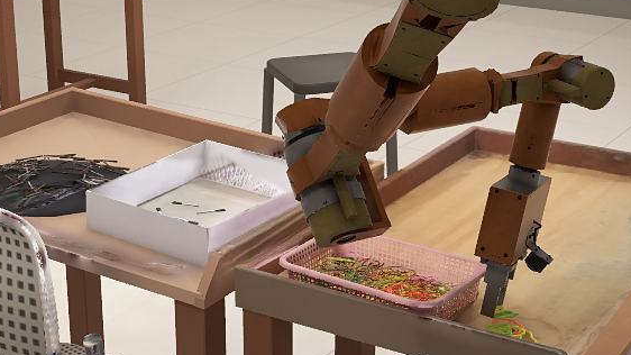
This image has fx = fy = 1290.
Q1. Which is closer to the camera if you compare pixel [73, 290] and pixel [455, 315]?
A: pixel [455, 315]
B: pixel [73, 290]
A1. A

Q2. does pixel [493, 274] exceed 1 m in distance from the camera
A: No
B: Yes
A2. B

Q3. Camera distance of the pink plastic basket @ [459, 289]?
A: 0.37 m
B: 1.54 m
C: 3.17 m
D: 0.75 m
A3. B

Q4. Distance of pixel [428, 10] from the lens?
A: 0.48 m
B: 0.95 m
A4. B

